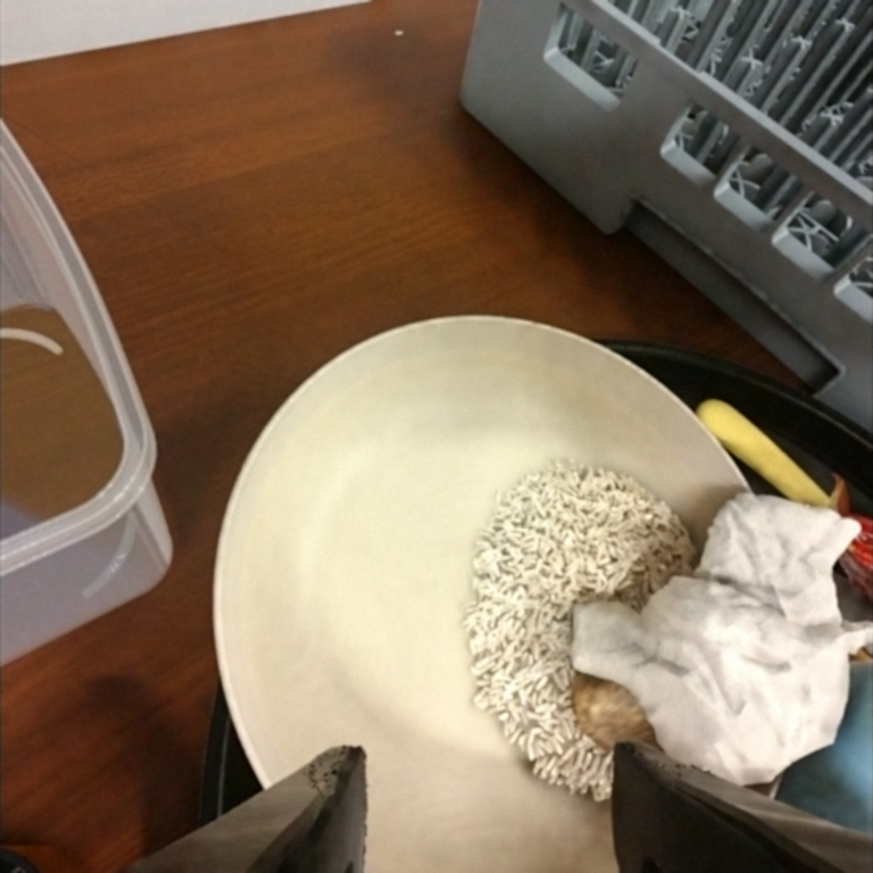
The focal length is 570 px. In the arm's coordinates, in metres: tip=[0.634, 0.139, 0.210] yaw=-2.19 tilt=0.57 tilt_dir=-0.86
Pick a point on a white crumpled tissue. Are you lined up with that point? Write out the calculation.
White crumpled tissue: pixel (716, 638)
Spot straight below the gripper: (392, 767)
Gap right in the picture: about 0.097 m
Gap up in the picture: about 0.037 m
Picture right, in the arm's axes = (cos(yaw), sin(yaw)) = (cos(-2.19), sin(-2.19)) = (-0.580, -0.814)
Picture up, in the arm's axes = (-sin(yaw), cos(yaw)) = (0.814, -0.580)
Move = gap right * picture right + gap up * picture up = 0.097 * (-0.580, -0.814) + 0.037 * (0.814, -0.580) = (-0.026, -0.100) m
Goal = tip + move = (0.634, 0.139) + (-0.026, -0.100) = (0.608, 0.039) m
Length of the move = sqrt((-0.026)^2 + (-0.100)^2) = 0.103 m
Lined up (within 0.02 m)? 0.103 >= 0.02, so no
